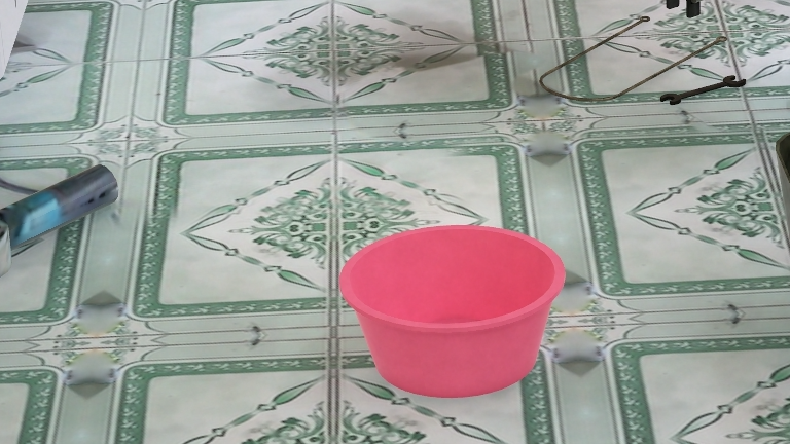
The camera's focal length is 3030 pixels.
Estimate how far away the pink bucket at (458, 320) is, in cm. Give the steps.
Real size: about 23.7 cm
Opposite edges: (355, 311), (550, 311)
Size in the image = 550 - 355 = 195 px
Depth = focal length * real size / size in the image = 3030 * 23.7 / 195 = 368.3 cm
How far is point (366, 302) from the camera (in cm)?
376.1
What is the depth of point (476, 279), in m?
3.827
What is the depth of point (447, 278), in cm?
383.1
